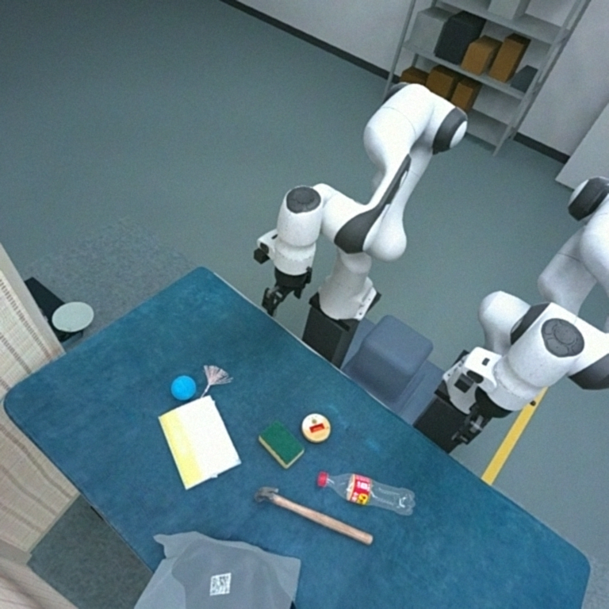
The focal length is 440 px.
Q1. Compare the depth of the blue ball at 185,390 and the hammer at 267,492; which is closer to the camera? Format: JSON
A1. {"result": "hammer"}

Q2. Under 2900 millimeters from the camera, the pale oval disc at 84,314? Format: JSON
A2. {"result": true}

Q3. Of the two, the surface at 423,108 and the surface at 185,427, which one is farther back? Format: JSON
A3. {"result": "surface at 185,427"}

Q4. Relative to the surface at 492,379, how far back does the sponge at 272,442 sit (mm)? Format: JSON
A4. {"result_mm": 366}

Q5. camera to the surface at 272,430 distance pls
Use mm. Format: JSON
A5. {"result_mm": 1181}

Q6. How far away does the surface at 437,135 sit from the point where this was shot (mm)? Format: JSON
A6. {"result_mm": 1060}

